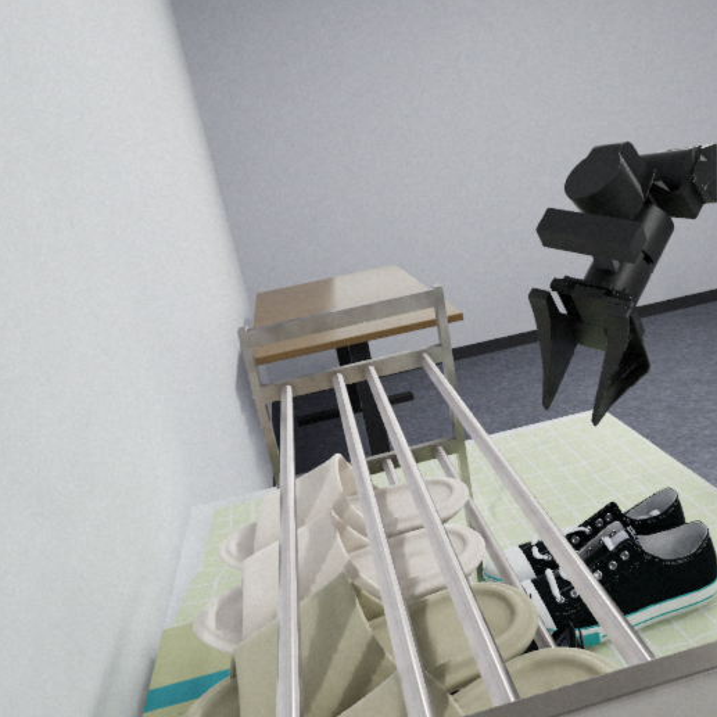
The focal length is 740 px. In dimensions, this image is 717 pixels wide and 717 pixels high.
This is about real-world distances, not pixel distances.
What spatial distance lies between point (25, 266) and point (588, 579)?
721mm

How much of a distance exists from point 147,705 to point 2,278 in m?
0.473

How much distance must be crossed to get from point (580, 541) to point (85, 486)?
1.904 ft

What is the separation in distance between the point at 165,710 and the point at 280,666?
1.715 feet

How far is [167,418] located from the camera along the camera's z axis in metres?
1.384

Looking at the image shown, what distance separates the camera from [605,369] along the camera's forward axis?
671mm

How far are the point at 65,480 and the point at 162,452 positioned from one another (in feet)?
1.569

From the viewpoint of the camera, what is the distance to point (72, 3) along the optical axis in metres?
1.497

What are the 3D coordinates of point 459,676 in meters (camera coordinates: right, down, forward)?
(0.064, 0.199, 0.445)

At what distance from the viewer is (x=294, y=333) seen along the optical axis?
0.796m

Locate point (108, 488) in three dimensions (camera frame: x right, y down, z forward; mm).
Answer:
(-306, 165, 938)

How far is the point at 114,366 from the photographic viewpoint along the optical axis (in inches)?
43.87

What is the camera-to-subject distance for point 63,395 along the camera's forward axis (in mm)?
864

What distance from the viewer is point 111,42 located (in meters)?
1.837

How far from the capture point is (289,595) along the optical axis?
0.405 metres

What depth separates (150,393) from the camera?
1.302 metres

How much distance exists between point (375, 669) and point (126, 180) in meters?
1.359

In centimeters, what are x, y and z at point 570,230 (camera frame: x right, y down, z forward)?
(18.6, -10.9, 64.3)
